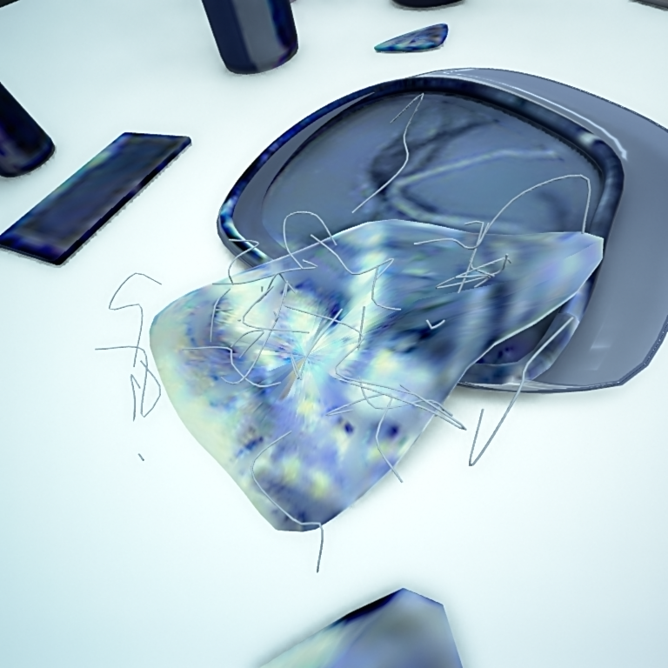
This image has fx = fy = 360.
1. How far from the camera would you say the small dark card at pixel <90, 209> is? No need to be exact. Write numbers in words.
seventeen centimetres
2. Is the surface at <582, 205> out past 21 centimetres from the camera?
no
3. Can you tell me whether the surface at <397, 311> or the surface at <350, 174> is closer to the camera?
the surface at <397, 311>
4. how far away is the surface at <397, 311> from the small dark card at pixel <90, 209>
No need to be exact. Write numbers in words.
sixteen centimetres
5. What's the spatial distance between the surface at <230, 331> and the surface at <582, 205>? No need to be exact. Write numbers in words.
thirteen centimetres
